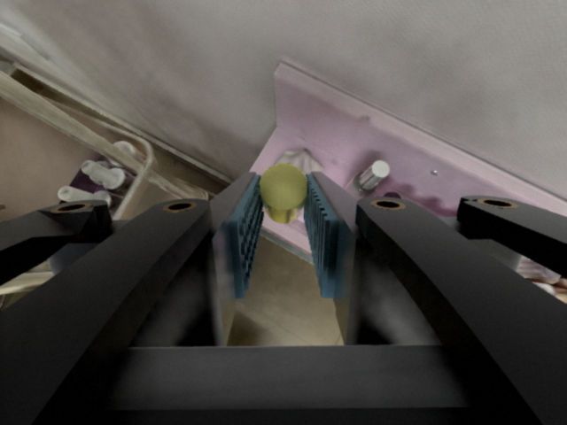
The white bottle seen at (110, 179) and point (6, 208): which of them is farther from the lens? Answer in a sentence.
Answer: Between the white bottle seen at (110, 179) and point (6, 208), the greater distance from the camera belongs to point (6, 208).
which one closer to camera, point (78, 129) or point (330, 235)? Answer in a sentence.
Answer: Looking at point (78, 129) and point (330, 235), the camera sits closer to point (330, 235).
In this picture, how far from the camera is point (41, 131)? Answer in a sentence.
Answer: The distance between the lens and point (41, 131) is 408 mm.
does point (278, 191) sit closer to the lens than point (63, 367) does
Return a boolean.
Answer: false
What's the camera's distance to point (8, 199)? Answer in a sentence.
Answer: In this image, the depth of point (8, 199) is roughly 385 mm.
